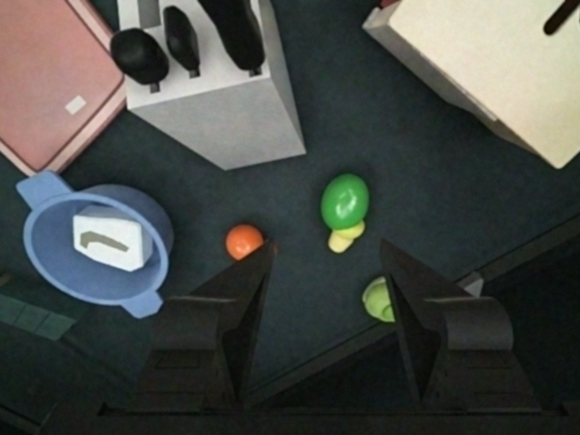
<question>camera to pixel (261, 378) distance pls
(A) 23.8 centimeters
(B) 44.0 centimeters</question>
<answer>B</answer>
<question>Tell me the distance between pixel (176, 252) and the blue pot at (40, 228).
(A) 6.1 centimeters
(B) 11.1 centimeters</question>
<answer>B</answer>
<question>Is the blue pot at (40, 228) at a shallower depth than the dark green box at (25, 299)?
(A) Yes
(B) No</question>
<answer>A</answer>
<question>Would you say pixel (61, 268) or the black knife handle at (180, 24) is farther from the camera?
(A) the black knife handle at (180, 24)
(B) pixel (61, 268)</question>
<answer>B</answer>
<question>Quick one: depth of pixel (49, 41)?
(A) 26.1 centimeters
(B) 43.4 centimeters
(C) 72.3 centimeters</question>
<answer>A</answer>
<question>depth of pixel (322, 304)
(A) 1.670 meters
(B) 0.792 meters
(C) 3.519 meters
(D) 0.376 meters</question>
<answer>D</answer>
